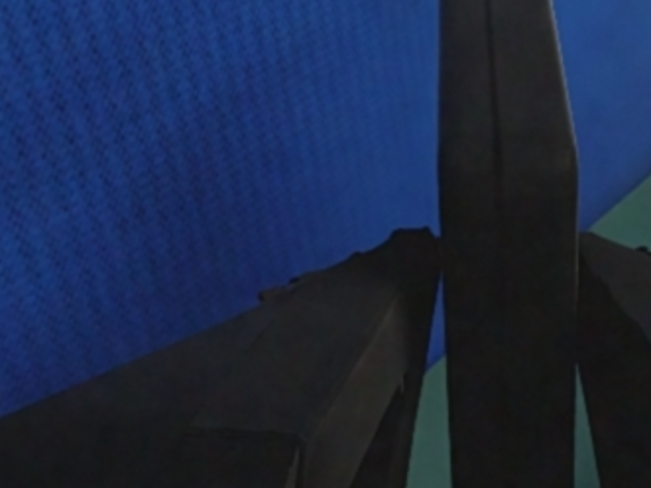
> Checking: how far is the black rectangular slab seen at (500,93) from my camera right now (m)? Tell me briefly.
Roughly 0.143 metres from the viewpoint.
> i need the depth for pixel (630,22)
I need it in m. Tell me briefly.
0.399 metres from the camera.
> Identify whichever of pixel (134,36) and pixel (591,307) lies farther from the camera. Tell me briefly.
pixel (134,36)
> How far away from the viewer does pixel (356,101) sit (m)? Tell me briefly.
Roughly 0.284 metres from the viewpoint.
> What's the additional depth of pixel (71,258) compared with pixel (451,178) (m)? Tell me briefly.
0.092 metres farther.
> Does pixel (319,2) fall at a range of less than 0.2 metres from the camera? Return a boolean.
false
